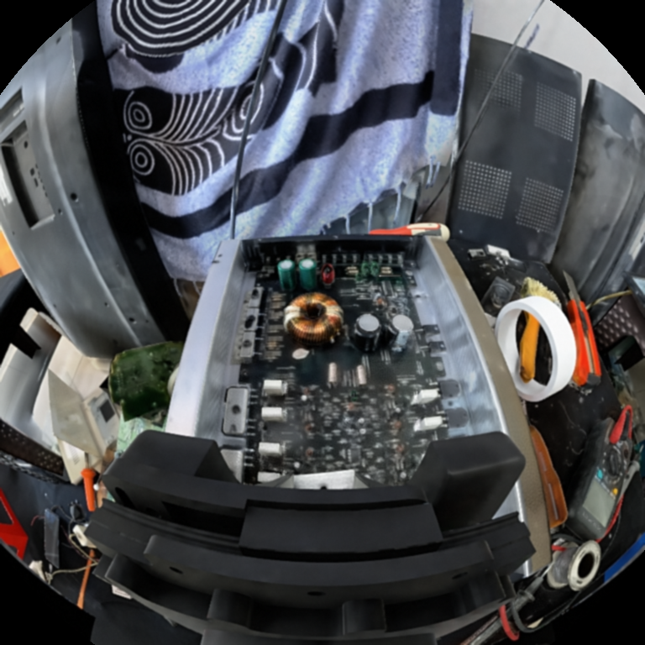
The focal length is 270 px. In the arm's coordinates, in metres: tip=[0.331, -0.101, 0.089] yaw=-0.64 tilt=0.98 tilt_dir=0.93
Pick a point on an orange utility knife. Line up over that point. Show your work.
Orange utility knife: pixel (582, 334)
Going straight down, the gripper lands at: (323, 483)
Error right in the picture: about 0.315 m
Error up in the picture: about 0.113 m
Picture right, in the arm's axes = (cos(yaw), sin(yaw)) = (cos(-0.64), sin(-0.64)) = (0.802, -0.597)
Picture up, in the arm's axes = (-sin(yaw), cos(yaw)) = (0.597, 0.802)
Move = error right * picture right + error up * picture up = 0.315 * (0.802, -0.597) + 0.113 * (0.597, 0.802) = (0.320, -0.097) m
Target = tip + move = (0.331, -0.101) + (0.320, -0.097) = (0.651, -0.198) m
Length of the move = sqrt(0.320^2 + (-0.097)^2) = 0.334 m
Lined up before moving (within 0.02 m)? 0.334 >= 0.02, so no
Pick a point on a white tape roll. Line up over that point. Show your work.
White tape roll: pixel (542, 306)
Going straight down, the gripper lands at: (323, 483)
Error right in the picture: about 0.168 m
Error up in the picture: about 0.095 m
Picture right, in the arm's axes = (cos(yaw), sin(yaw)) = (cos(-0.64), sin(-0.64)) = (0.802, -0.597)
Picture up, in the arm's axes = (-sin(yaw), cos(yaw)) = (0.597, 0.802)
Move = error right * picture right + error up * picture up = 0.168 * (0.802, -0.597) + 0.095 * (0.597, 0.802) = (0.191, -0.024) m
Target = tip + move = (0.331, -0.101) + (0.191, -0.024) = (0.522, -0.125) m
Length of the move = sqrt(0.191^2 + (-0.024)^2) = 0.193 m
Lined up before moving (within 0.02 m)? 0.193 >= 0.02, so no
